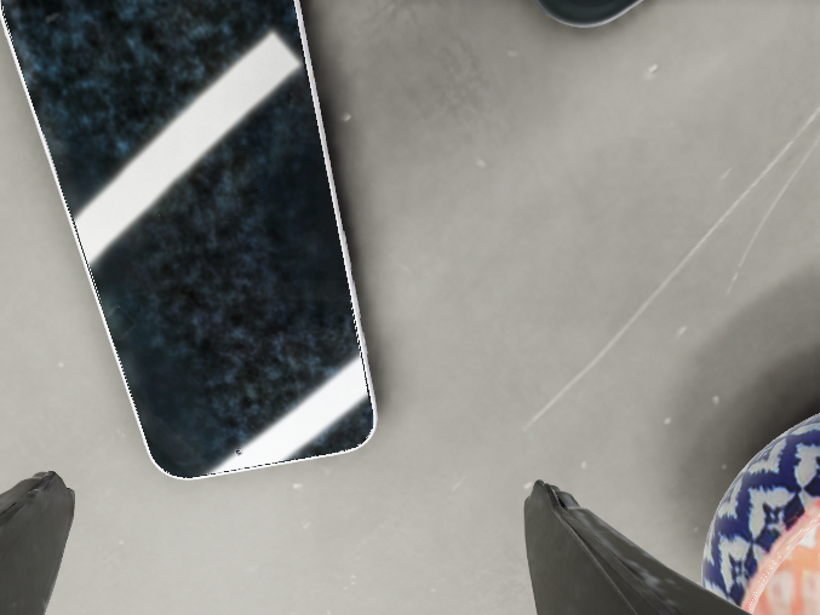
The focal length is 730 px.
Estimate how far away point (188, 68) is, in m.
0.18
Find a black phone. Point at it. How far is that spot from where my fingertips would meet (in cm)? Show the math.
Where the fingertips would meet: pixel (301, 462), depth ≈ 13.7 cm
Black phone: pixel (202, 268), depth ≈ 20.1 cm
Ahead = object depth - fingertip depth = 20.1 - 13.7 = 6.4 cm
Right of the fingertips ≈ -3.2 cm
Down from the fingertips ≈ -4.3 cm
Total distance = √(ahead² + right² + down²) = √(6.4² + (-3.2)² + (-4.3)²) = 8.3 cm
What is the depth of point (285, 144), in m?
0.19
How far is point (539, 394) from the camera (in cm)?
23.2
